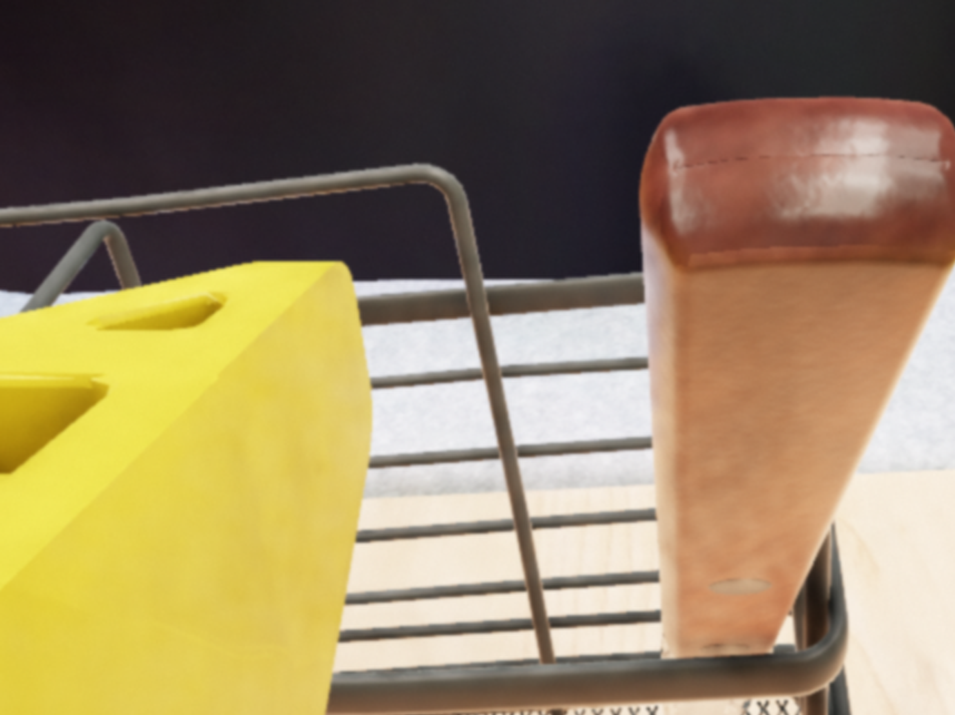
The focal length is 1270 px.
Q: Going 400 mm along the direction the fingers point: short of the spot at pixel (389, 616) still?
[A] No [B] Yes
A: A
Q: Camera view: the black wire utensil holder at (405, 694) left or right of the gripper?
[A] left [B] right
A: A
Q: The spot at pixel (545, 694) is on the left or the right of the end effector?
[A] right [B] left
A: B
Q: gripper to the spot at pixel (389, 616): go left or go right?
[A] left [B] right
A: A
Q: Is the black wire utensil holder at (405, 694) still farther away than 8.5 mm along the line the tool tip is pointing?
[A] Yes [B] No
A: A
